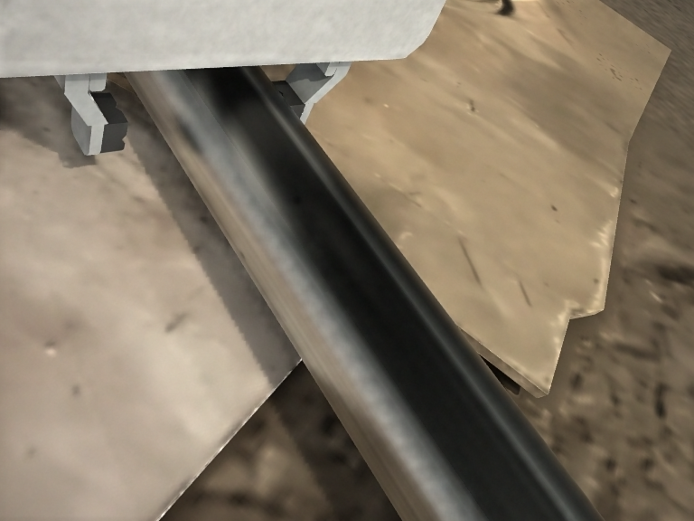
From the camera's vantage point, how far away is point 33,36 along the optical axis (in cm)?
17.1

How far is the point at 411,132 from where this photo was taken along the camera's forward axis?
0.37 metres

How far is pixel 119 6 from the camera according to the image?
0.588ft

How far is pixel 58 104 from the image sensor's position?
281 mm

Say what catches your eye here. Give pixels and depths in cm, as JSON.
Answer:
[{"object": "dark grey metal pipe", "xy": [462, 419], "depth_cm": 17.9}]

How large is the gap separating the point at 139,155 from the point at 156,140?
0.048 feet

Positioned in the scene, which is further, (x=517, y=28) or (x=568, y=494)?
(x=517, y=28)

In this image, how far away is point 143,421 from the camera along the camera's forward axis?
20.5cm

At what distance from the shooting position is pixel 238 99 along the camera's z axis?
0.764 feet

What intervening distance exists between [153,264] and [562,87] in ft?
1.34

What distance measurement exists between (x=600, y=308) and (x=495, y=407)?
17.7 centimetres

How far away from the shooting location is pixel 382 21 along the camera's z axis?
253 mm

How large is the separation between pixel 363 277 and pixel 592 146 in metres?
0.34

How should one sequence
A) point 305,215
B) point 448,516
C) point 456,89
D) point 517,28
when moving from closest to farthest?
point 448,516, point 305,215, point 456,89, point 517,28

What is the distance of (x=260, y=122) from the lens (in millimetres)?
228

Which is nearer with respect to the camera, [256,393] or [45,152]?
[256,393]

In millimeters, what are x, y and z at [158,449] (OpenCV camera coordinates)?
(-64, 64, 201)

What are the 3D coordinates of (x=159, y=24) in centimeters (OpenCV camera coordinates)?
(-6.1, -7.6, 19.2)
